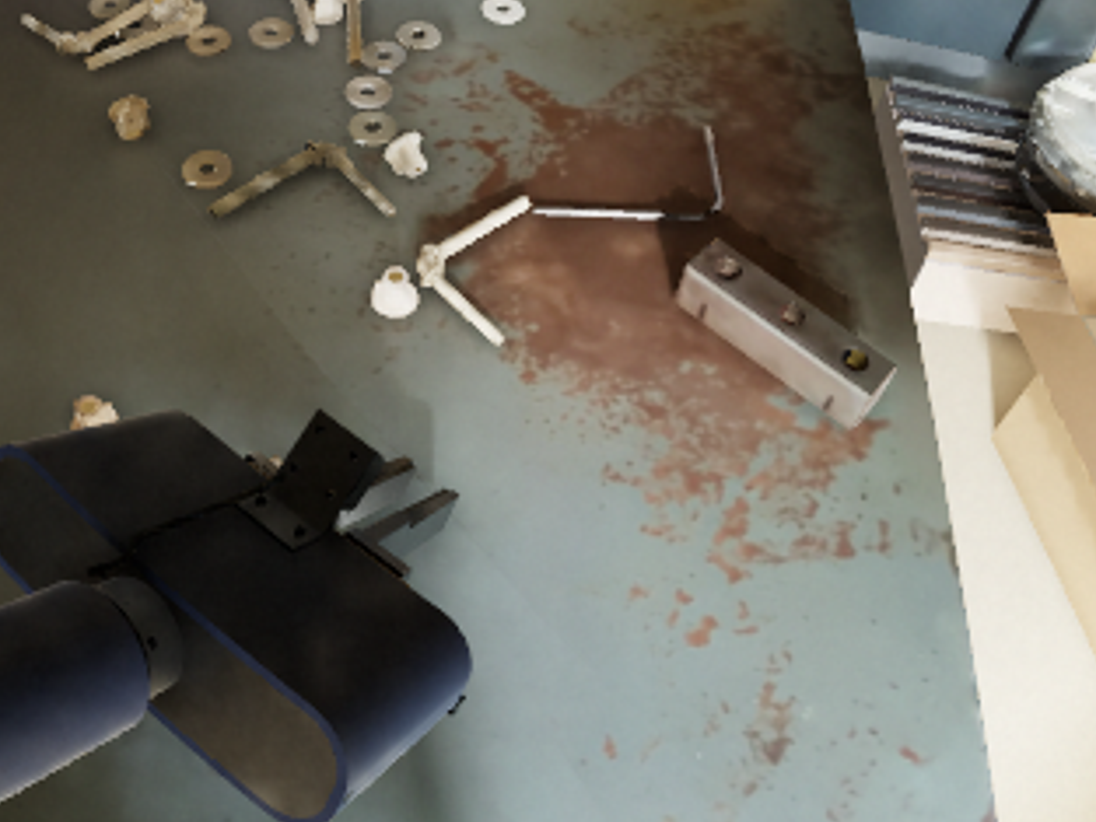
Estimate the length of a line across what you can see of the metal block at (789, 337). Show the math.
Actual size ≈ 12.1 cm
Edges: (686, 264), (878, 401)
Size in pixels = √((878 − 686)² + (401 − 264)²) = 236 px
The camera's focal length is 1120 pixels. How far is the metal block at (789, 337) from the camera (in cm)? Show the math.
Distance = focal length × actual size ÷ size in pixels = 1120 × 12.1 ÷ 236 = 57.4 cm
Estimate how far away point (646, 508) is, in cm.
51.6
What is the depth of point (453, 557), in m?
0.474
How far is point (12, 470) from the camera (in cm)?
30.8
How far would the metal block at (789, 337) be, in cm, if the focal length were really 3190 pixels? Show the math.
Distance = focal length × actual size ÷ size in pixels = 3190 × 12.1 ÷ 236 = 163.6 cm
